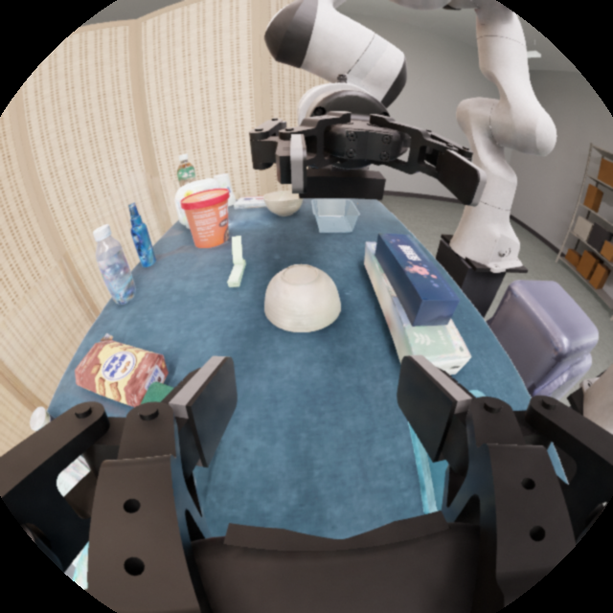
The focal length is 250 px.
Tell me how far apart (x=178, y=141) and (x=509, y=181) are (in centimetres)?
110.8

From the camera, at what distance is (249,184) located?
92.3 centimetres

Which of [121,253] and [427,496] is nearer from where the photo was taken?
[427,496]

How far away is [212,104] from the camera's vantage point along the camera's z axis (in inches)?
27.00

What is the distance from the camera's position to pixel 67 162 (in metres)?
0.501

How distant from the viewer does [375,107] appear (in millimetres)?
150

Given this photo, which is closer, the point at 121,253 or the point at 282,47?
the point at 282,47

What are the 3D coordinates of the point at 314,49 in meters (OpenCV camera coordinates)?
(0.009, -0.281, 0.166)

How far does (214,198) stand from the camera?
1.522 ft

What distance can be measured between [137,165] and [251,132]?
105.3 centimetres

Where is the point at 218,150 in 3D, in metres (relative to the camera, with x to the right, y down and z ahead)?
(-0.350, -0.622, 0.816)

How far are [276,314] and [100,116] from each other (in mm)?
1078

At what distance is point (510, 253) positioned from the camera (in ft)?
1.509

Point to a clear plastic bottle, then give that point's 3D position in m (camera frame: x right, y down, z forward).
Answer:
[111,265], at (-0.337, -0.070, 0.333)

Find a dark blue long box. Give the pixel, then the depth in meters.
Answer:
(429,298), 0.249 meters

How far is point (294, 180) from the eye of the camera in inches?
3.82

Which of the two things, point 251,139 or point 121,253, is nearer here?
point 251,139

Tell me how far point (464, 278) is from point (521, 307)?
0.518 ft

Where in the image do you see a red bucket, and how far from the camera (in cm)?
(215, 222), 50.5 cm

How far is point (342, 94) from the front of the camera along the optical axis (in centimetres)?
14.3

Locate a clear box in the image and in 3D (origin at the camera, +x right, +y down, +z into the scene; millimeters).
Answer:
(334, 213), at (79, -260, 656)
